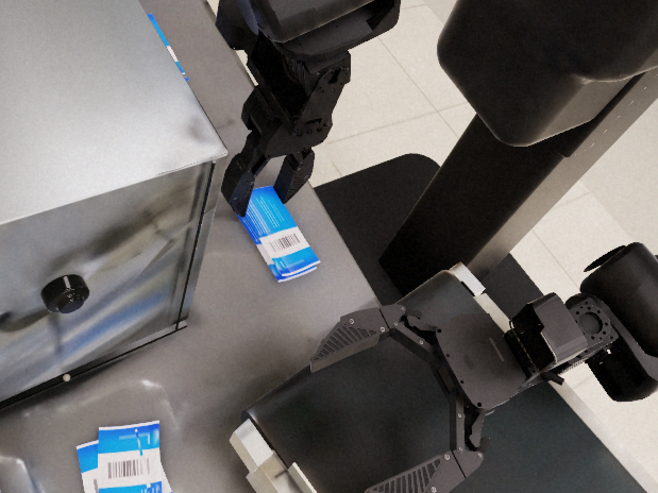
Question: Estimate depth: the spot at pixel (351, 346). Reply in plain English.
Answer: Maybe 21.9 in.

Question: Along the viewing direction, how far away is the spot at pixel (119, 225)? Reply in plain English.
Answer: I'd say 19.0 in.

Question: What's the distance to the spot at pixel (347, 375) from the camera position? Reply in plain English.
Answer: Looks like 25.5 in.

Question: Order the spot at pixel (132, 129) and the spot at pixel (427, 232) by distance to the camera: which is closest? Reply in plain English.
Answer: That would be the spot at pixel (132, 129).

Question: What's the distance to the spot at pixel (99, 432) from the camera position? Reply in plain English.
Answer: Around 24.5 in.

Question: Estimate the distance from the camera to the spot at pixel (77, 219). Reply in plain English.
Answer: Depth: 17.6 in.

